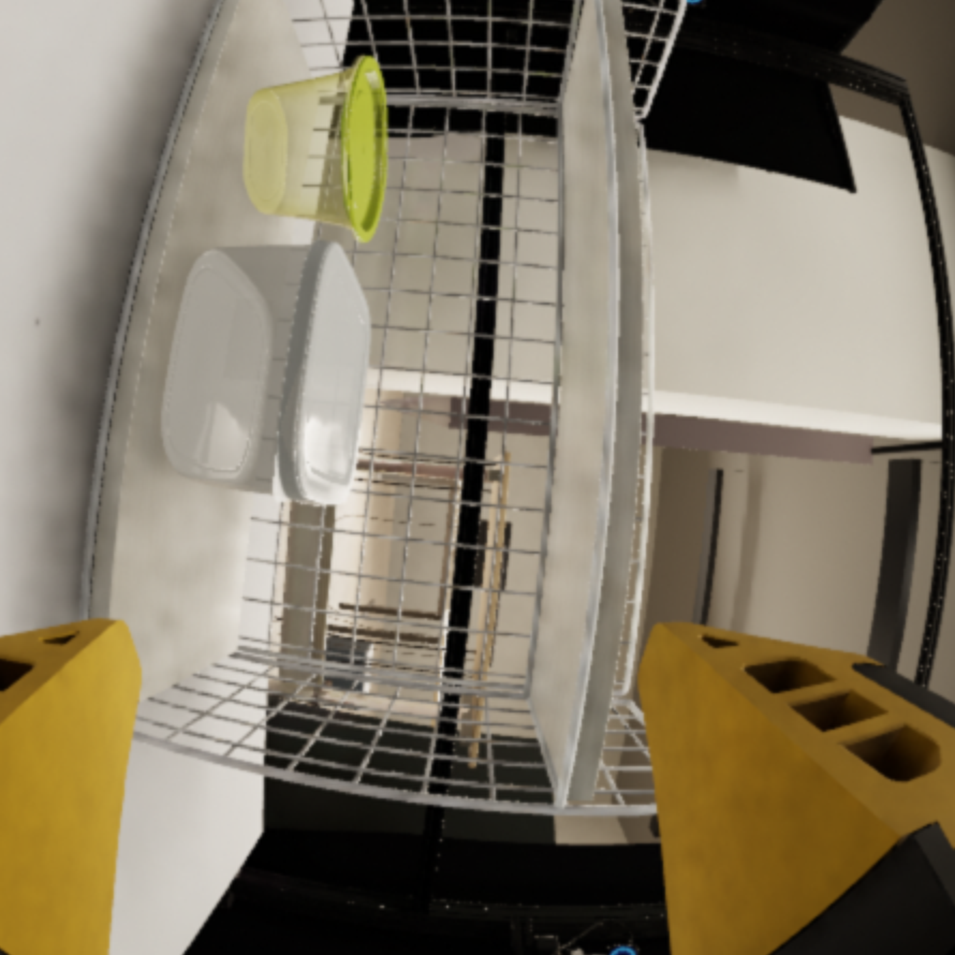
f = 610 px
Query: Along the gripper frame's vertical axis, how far is the translucent tub at <282, 119> from where the gripper points?
A: down: 3.8 inches
B: up: 3.8 inches
Result: B: up: 3.8 inches
Query: Along the gripper frame's vertical axis, how far is pixel <269, 26> from where the gripper points?
A: up: 6.2 inches
B: down: 6.2 inches
Result: A: up: 6.2 inches
Query: Along the gripper frame's vertical axis, how far is pixel <475, 683> from where the gripper points?
A: down: 7.9 inches
B: up: 7.9 inches
Result: A: down: 7.9 inches
Query: what's the side-to-side gap from the fingers to the translucent tub at <282, 119>
A: right: 2.2 inches
B: left: 2.2 inches
Result: B: left: 2.2 inches
Query: what is distance of the translucent tub at <282, 119> to the camera
A: 10.7 inches
B: 22.3 inches
Result: A: 10.7 inches
Query: From the jaws, how far left or right is the translucent box at <237, 415>?
A: right: 2.3 inches
B: left: 2.3 inches
Result: B: left: 2.3 inches
